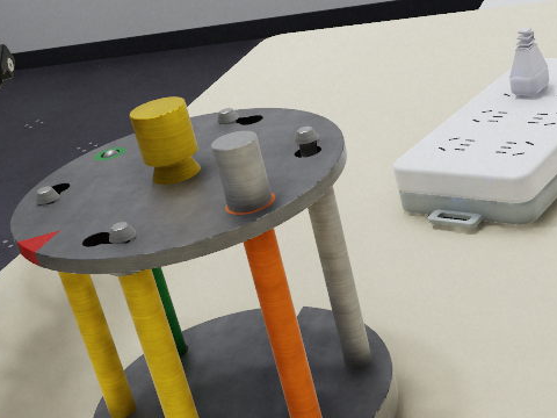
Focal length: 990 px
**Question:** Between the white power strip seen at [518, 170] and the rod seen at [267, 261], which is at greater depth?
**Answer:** the white power strip

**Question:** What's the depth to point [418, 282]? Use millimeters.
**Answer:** 507 mm

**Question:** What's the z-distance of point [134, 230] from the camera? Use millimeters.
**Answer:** 341 mm

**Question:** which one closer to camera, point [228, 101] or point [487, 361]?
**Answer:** point [487, 361]

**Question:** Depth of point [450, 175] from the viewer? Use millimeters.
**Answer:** 547 mm

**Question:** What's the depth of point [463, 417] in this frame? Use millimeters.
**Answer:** 403 mm

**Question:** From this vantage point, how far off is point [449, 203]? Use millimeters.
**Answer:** 557 mm

